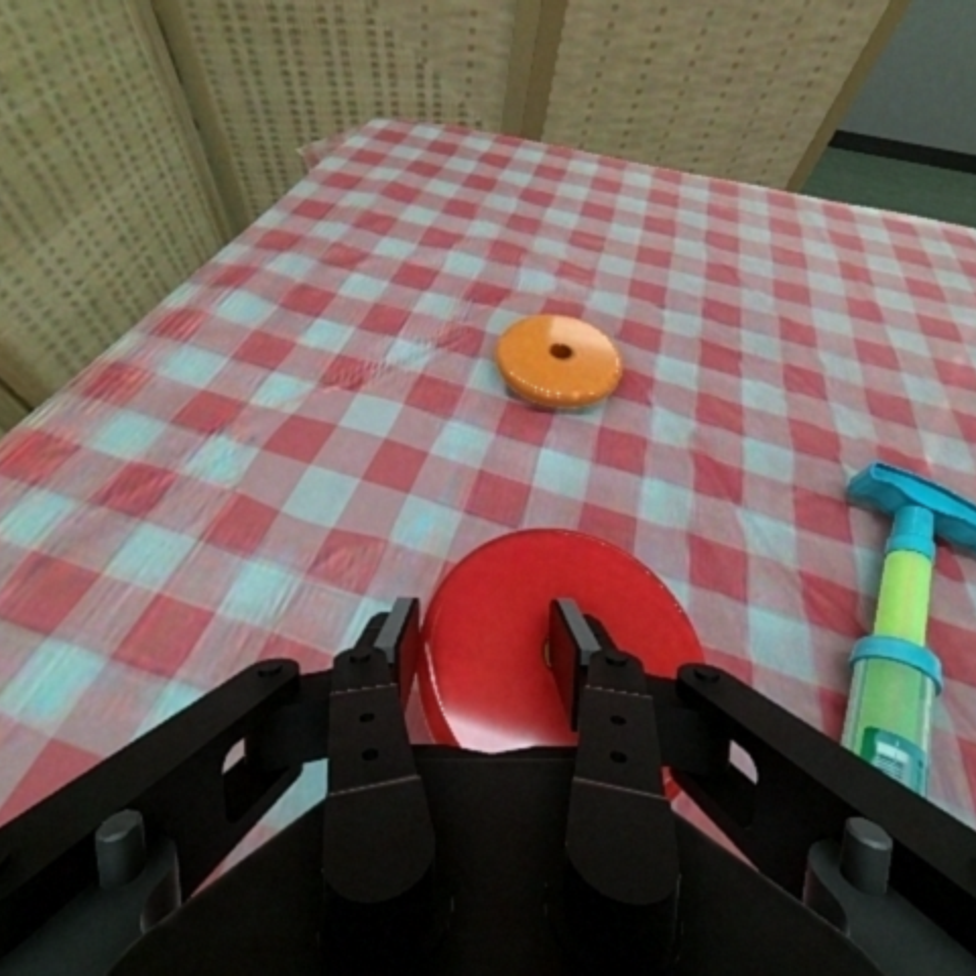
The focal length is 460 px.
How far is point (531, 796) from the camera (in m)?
0.07
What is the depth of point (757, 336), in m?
0.37
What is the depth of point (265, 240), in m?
0.39
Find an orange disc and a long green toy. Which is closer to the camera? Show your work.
Orange disc: at (582, 369), depth ≈ 30.7 cm
Long green toy: at (885, 684), depth ≈ 19.3 cm
Comparison: 19.3 < 30.7
Closer: long green toy
